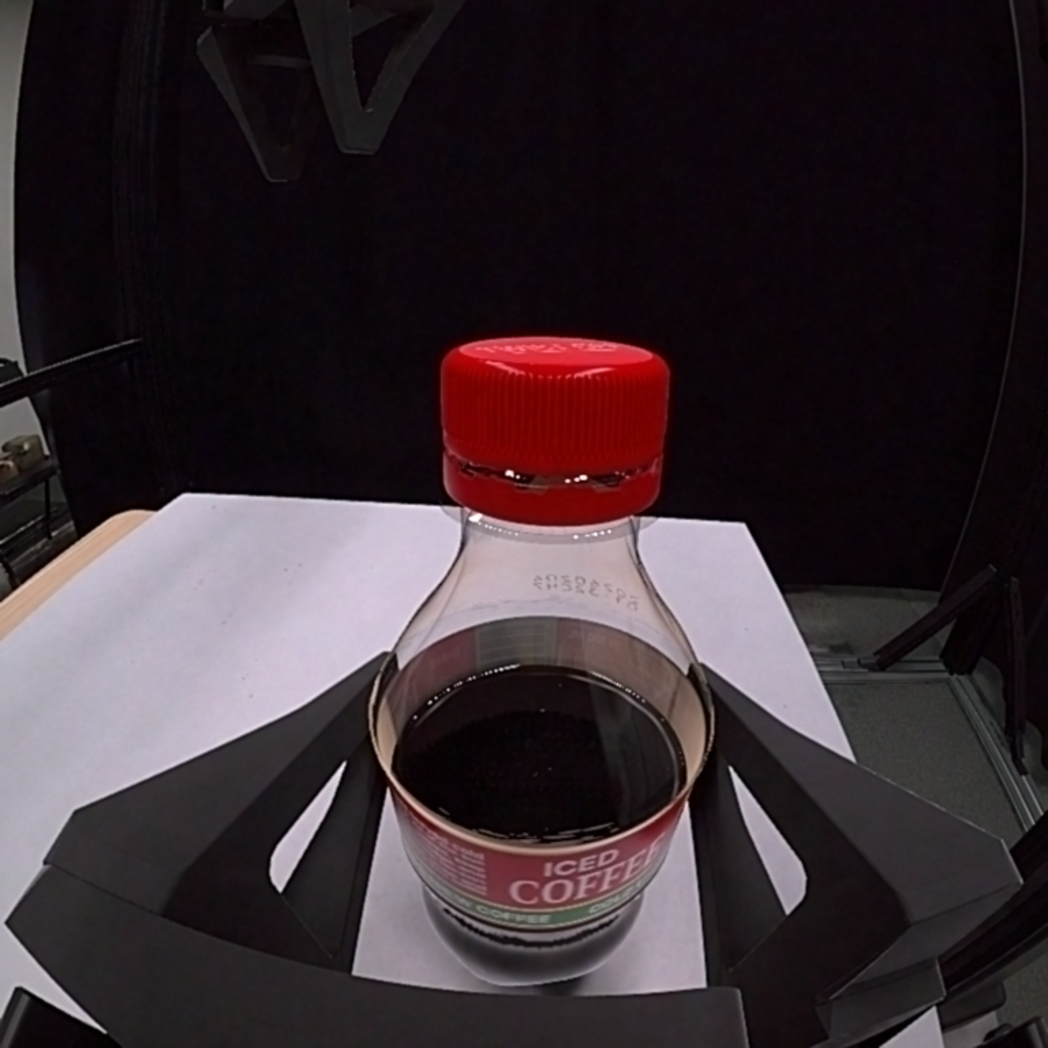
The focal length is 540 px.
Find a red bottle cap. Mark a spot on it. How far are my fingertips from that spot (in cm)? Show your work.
Where the fingertips would meet: pixel (542, 681), depth ~ 11.2 cm
Red bottle cap: pixel (577, 386), depth ~ 5.6 cm
Ahead = object depth - fingertip depth = 5.6 - 11.2 = -5.6 cm
Right of the fingertips ~ 0.2 cm
Down from the fingertips ~ -4.8 cm
Total distance = sqrt(ahead**2 + right**2 + down**2) = sqrt((-5.6)**2 + 0.2**2 + (-4.8)**2) = 7.4 cm
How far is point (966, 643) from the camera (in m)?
1.029
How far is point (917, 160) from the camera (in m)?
0.860
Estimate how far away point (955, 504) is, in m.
1.253
